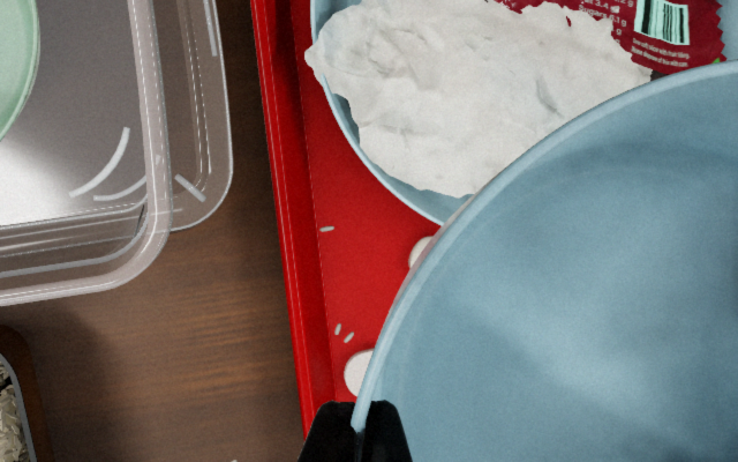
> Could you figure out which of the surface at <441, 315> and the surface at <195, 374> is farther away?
surface at <195, 374>
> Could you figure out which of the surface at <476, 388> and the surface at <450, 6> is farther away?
surface at <450, 6>
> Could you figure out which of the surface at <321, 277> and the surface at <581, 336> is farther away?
surface at <321, 277>
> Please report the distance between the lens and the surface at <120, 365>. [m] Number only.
0.325
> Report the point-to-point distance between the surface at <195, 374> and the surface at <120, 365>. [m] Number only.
0.031
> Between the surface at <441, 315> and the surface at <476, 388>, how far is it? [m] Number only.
0.016
